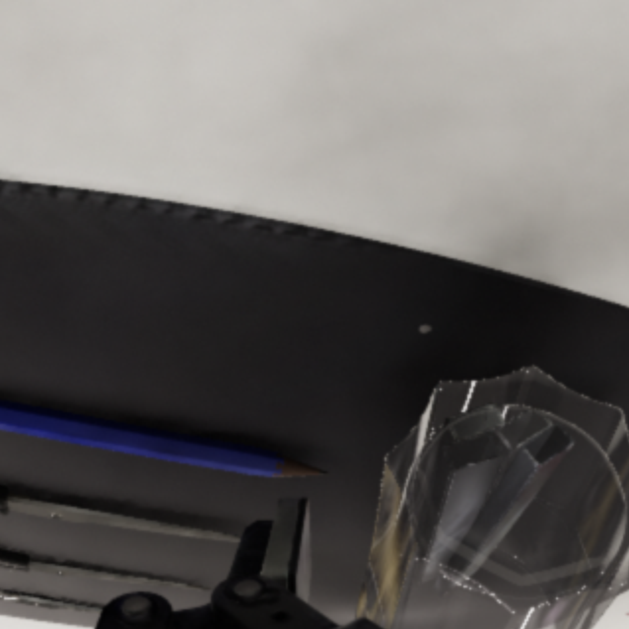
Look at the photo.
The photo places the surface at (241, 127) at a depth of 10.5 cm.
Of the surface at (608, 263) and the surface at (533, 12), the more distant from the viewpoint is the surface at (608, 263).
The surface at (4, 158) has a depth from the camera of 10.8 cm.
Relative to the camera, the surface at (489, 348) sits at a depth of 14.6 cm.
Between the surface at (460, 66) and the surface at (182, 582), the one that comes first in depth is the surface at (460, 66).
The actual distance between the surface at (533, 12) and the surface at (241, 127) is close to 4.8 cm.
